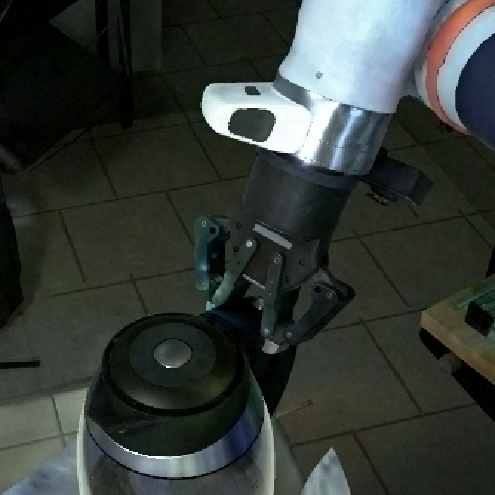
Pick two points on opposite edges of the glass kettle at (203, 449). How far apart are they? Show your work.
Real span ≈ 14.9 cm
Endpoints: (78, 429), (273, 461)
Apparent span = √((273 − 78)² + (461 − 429)²) = 198 px
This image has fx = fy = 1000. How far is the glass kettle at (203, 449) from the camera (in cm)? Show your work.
Depth = focal length × real span / apparent span = 1000 × 14.9 / 198 = 75.3 cm
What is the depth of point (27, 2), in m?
2.24
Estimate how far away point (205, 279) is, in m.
0.79
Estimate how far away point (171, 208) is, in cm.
274.4
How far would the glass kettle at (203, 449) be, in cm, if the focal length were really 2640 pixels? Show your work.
Depth = focal length × real span / apparent span = 2640 × 14.9 / 198 = 198.7 cm
